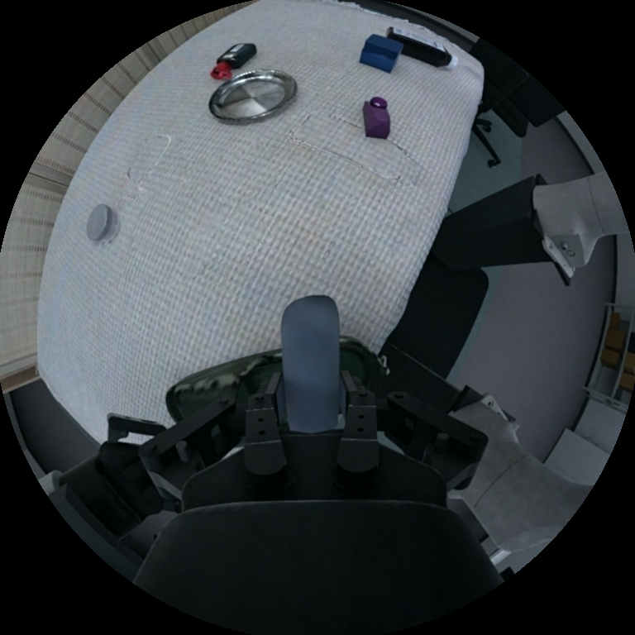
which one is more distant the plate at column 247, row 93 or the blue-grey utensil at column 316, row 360 plate
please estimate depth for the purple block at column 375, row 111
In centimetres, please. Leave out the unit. 19.8
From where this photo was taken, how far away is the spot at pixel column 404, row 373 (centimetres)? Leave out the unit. 46.3
